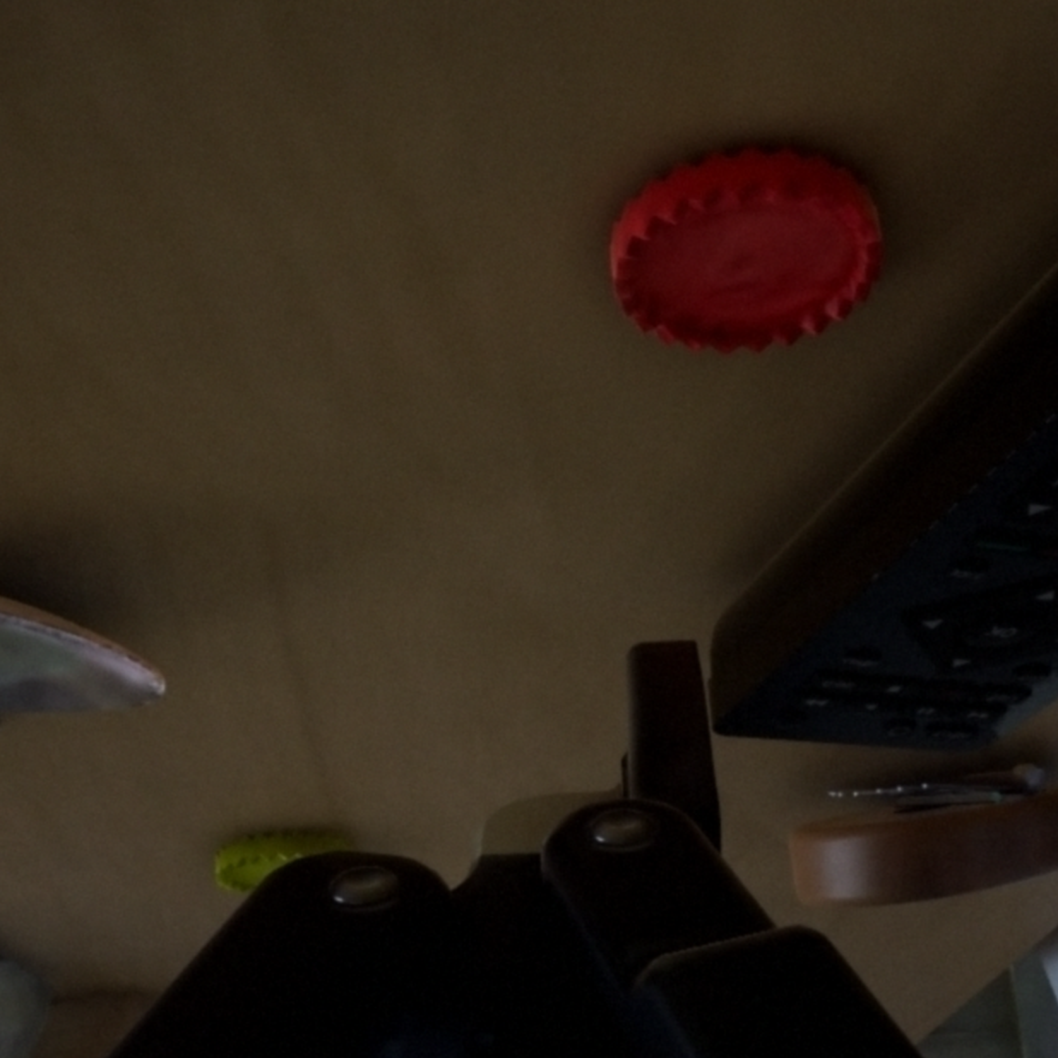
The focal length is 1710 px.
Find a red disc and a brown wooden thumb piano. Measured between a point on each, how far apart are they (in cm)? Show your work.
Red disc: pixel (728, 242), depth ≈ 20.0 cm
Brown wooden thumb piano: pixel (935, 841), depth ≈ 36.1 cm
Difference across the image ≈ 10.1 cm
Depth difference = 36.1 − 20.0 = 16.1 cm
Straight-line distance = √(difference across the image² + depth difference²) = √(10.1² + 16.1²) = 19.0 cm
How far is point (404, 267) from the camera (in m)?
0.21
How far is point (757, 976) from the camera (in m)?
0.10
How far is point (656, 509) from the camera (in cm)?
26.8
